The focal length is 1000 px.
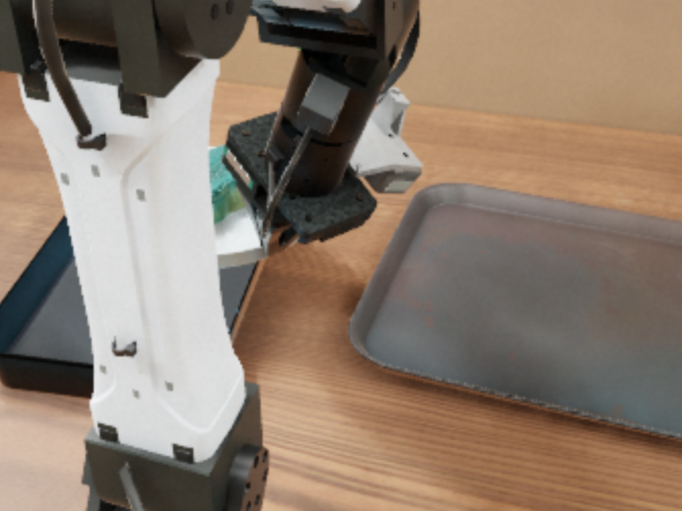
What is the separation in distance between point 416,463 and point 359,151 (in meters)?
0.224

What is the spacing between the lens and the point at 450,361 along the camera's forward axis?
79.3cm

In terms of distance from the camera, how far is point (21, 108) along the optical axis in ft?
3.768

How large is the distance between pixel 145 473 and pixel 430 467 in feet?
0.924

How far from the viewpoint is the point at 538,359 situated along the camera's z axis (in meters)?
0.800

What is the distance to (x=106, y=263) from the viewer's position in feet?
1.305

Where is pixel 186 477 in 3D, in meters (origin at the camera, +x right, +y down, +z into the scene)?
(-0.072, 0.104, 0.460)

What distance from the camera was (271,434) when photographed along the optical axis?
0.720m

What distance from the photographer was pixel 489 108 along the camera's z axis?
1.175 metres

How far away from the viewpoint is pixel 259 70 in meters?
1.210

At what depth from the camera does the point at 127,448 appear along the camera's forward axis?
465mm

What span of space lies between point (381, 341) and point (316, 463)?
0.479 ft

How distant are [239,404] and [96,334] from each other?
0.087m

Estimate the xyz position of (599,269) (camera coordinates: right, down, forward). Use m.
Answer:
(0.233, 0.013, 0.909)
